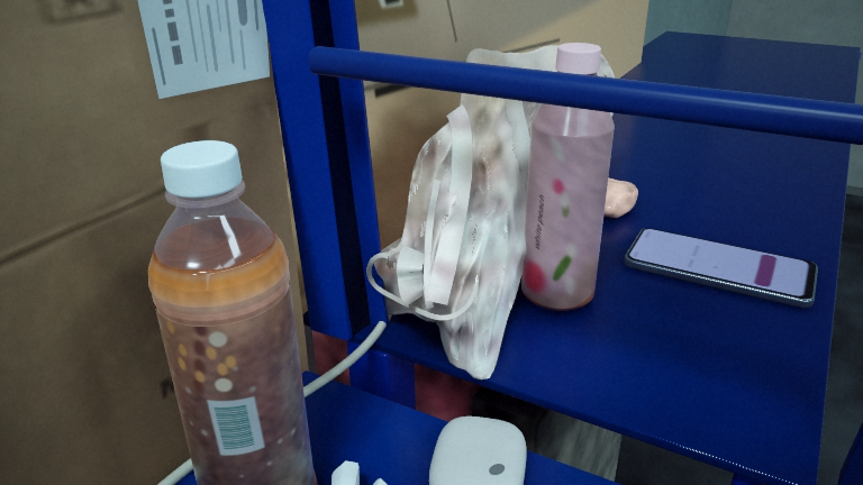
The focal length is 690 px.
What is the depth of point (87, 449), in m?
0.354
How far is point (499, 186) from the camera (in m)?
0.507
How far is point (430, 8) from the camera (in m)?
0.617
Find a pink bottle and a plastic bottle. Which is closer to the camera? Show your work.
Pink bottle: pixel (551, 239), depth ≈ 52.3 cm
Plastic bottle: pixel (247, 320), depth ≈ 29.7 cm
Compare the depths: 29.7 < 52.3
Closer to the camera: plastic bottle
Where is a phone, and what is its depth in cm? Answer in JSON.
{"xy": [781, 276], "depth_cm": 58.4}
